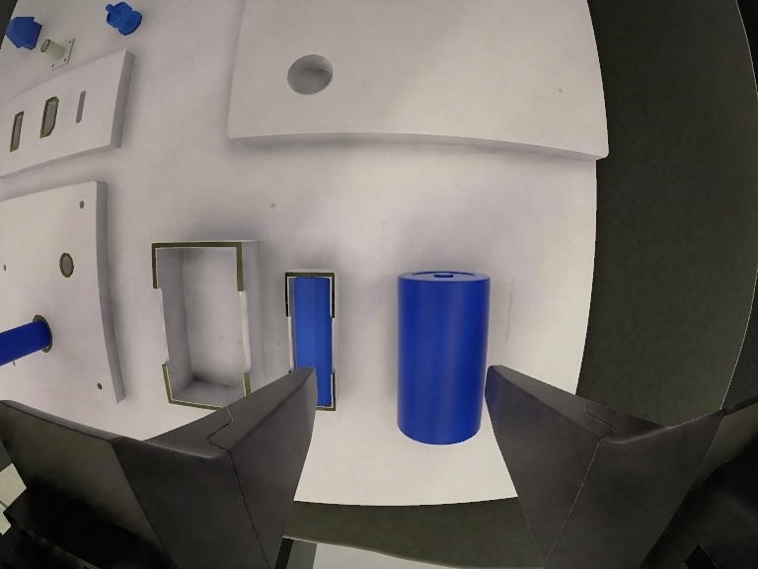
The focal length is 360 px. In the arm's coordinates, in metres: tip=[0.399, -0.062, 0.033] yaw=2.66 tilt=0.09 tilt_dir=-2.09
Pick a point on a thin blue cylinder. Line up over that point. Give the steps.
Thin blue cylinder: pixel (318, 293)
Going straight down, the gripper lands at: (397, 356)
Gap right in the image: about -0.029 m
Gap up in the image: about 0.022 m
Image right, in the arm's axes = (cos(yaw), sin(yaw)) = (cos(2.66), sin(2.66)) = (-0.886, 0.463)
Image up, in the arm's axes = (-sin(yaw), cos(yaw)) = (-0.463, -0.886)
Move = gap right * image right + gap up * image up = -0.029 * (-0.886, 0.463) + 0.022 * (-0.463, -0.886) = (0.016, -0.033) m
Goal = tip + move = (0.399, -0.062) + (0.016, -0.033) = (0.415, -0.095) m
Length of the move = sqrt(0.016^2 + (-0.033)^2) = 0.037 m
Lined up already (within 0.02 m)? 0.037 >= 0.02, so no
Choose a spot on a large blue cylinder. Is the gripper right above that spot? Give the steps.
Large blue cylinder: pixel (445, 304)
Going straight down, the gripper lands at: (397, 356)
Gap right in the image: about 0.013 m
Gap up in the image: about 0.022 m
Image right, in the arm's axes = (cos(yaw), sin(yaw)) = (cos(2.66), sin(2.66)) = (-0.886, 0.463)
Image up, in the arm's axes = (-sin(yaw), cos(yaw)) = (-0.463, -0.886)
Move = gap right * image right + gap up * image up = 0.013 * (-0.886, 0.463) + 0.022 * (-0.463, -0.886) = (-0.022, -0.013) m
Goal = tip + move = (0.399, -0.062) + (-0.022, -0.013) = (0.377, -0.075) m
Length of the move = sqrt((-0.022)^2 + (-0.013)^2) = 0.026 m
Lined up (within 0.02 m)? 0.026 >= 0.02, so no
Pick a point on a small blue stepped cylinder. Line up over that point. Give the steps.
Small blue stepped cylinder: pixel (130, 19)
Going straight down, the gripper lands at: (397, 356)
Gap right in the image: about -0.132 m
Gap up in the image: about 0.157 m
Image right, in the arm's axes = (cos(yaw), sin(yaw)) = (cos(2.66), sin(2.66)) = (-0.886, 0.463)
Image up, in the arm's axes = (-sin(yaw), cos(yaw)) = (-0.463, -0.886)
Move = gap right * image right + gap up * image up = -0.132 * (-0.886, 0.463) + 0.157 * (-0.463, -0.886) = (0.044, -0.200) m
Goal = tip + move = (0.399, -0.062) + (0.044, -0.200) = (0.443, -0.262) m
Length of the move = sqrt(0.044^2 + (-0.200)^2) = 0.205 m
Lined up already (within 0.02 m)? 0.205 >= 0.02, so no
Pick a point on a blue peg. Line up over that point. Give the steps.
Blue peg: pixel (25, 334)
Going straight down, the gripper lands at: (397, 356)
Gap right in the image: about -0.187 m
Gap up in the image: about 0.001 m
Image right, in the arm's axes = (cos(yaw), sin(yaw)) = (cos(2.66), sin(2.66)) = (-0.886, 0.463)
Image up, in the arm's axes = (-sin(yaw), cos(yaw)) = (-0.463, -0.886)
Move = gap right * image right + gap up * image up = -0.187 * (-0.886, 0.463) + 0.001 * (-0.463, -0.886) = (0.165, -0.087) m
Goal = tip + move = (0.399, -0.062) + (0.165, -0.087) = (0.564, -0.149) m
Length of the move = sqrt(0.165^2 + (-0.087)^2) = 0.187 m
Lined up already (within 0.02 m)? 0.187 >= 0.02, so no
